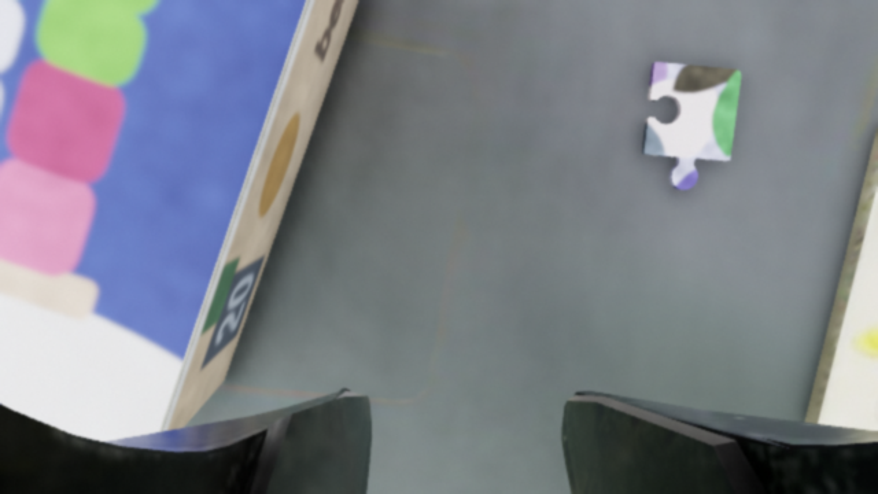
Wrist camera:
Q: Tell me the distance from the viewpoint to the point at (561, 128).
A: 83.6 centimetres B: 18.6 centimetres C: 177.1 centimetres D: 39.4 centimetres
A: B
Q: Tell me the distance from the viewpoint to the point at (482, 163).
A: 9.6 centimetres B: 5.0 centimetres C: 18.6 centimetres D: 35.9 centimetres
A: C
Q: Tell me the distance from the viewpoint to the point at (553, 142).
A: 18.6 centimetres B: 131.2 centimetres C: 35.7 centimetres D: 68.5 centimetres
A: A
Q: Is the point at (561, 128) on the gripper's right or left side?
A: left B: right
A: B
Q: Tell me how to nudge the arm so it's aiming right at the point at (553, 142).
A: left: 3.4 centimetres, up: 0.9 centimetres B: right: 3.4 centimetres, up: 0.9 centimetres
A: B
